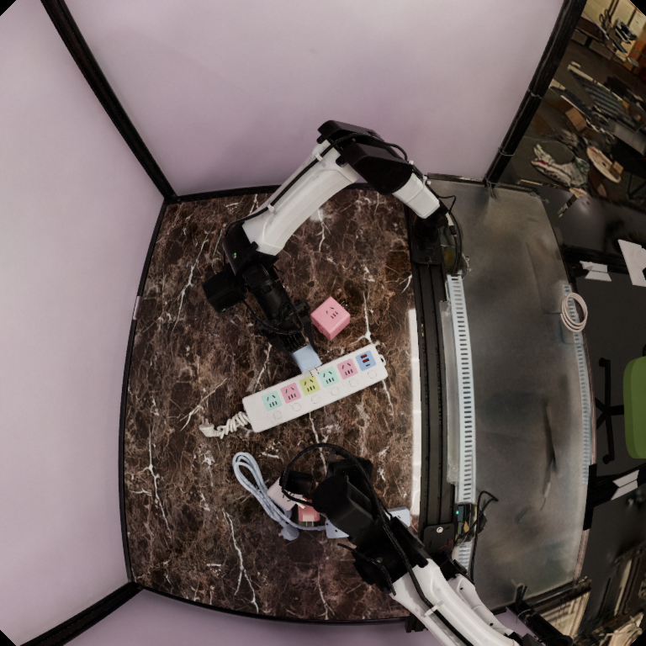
**Question:** Say the depth of the white power strip seen at (294,392). Round it. Tell me briefly.
**Answer:** Maybe 0.61 m.

**Question:** depth of the small blue block seen at (304,355)
Round it. Tell me briefly.
**Answer:** Around 0.58 m.

**Question:** What's the z-distance of the pink cube plug seen at (330,319) from the camera? Round it. Tell me briefly.
**Answer:** It's about 0.62 m away.

**Question:** The blue power strip seen at (290,529) and the white power strip seen at (294,392): distance? Round it. Tell me briefly.
**Answer:** Approximately 0.29 m.

**Question:** If I'm looking through this camera, how far away is the blue power strip seen at (290,529)? Round it. Tell me briefly.
**Answer:** It's 0.53 m away.

**Question:** What's the z-distance of the surface at (331,218) from the camera? Round it. Tell me briefly.
**Answer:** About 0.77 m from the camera.

**Question:** Tell me which of the surface at (480,460) and the surface at (164,203) is more distant from the lens. Tell me briefly.
**Answer:** The surface at (164,203) is more distant.

